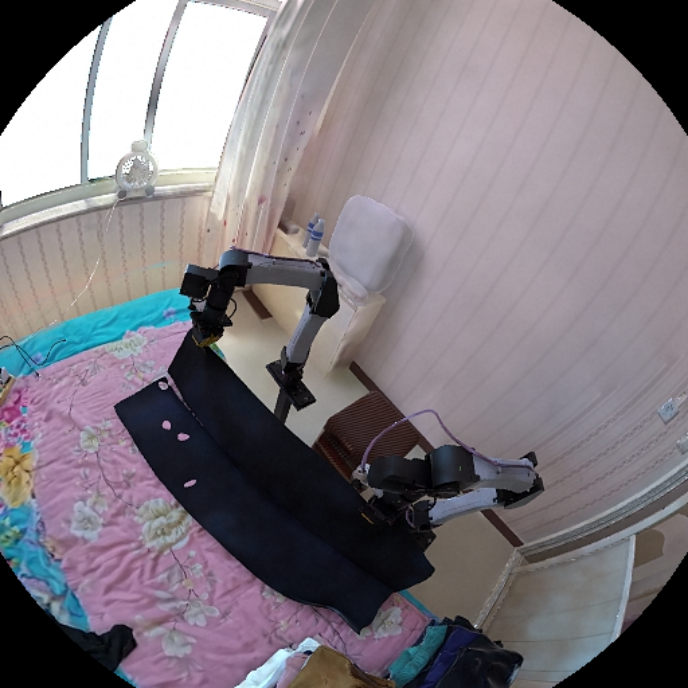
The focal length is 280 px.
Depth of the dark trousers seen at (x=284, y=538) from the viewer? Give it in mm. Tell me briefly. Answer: 585mm, roughly.
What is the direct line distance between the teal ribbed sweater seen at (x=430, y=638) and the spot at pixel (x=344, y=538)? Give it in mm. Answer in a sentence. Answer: I get 389mm.
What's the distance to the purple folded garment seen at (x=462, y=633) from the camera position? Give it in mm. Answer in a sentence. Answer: The purple folded garment seen at (x=462, y=633) sits about 355mm away.
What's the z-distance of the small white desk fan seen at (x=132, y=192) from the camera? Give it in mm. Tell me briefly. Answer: Roughly 940mm.
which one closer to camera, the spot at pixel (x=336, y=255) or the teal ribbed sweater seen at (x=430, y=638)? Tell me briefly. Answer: The teal ribbed sweater seen at (x=430, y=638).
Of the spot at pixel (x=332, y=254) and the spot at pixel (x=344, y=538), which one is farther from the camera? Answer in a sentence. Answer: I'd go with the spot at pixel (x=332, y=254).
